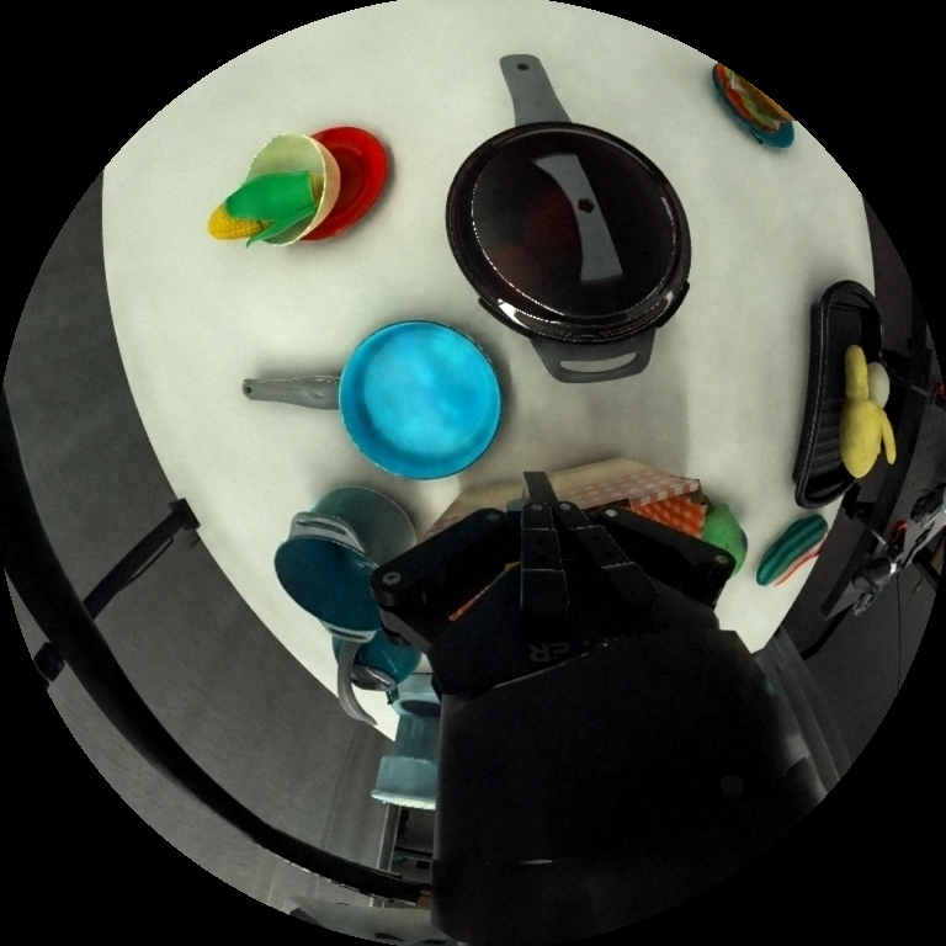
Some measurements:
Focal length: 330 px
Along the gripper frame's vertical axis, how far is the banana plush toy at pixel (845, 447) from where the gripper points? 32 millimeters up
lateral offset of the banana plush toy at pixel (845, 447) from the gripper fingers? 335 millimeters right
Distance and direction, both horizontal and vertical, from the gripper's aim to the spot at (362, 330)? 115 millimeters left / 87 millimeters up
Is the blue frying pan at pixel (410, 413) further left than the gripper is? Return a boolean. True
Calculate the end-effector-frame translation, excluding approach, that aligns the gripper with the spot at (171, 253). 328 millimeters left / 207 millimeters up
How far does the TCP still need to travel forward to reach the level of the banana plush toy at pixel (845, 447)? ~16 millimeters
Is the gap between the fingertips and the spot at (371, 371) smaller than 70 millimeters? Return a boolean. False
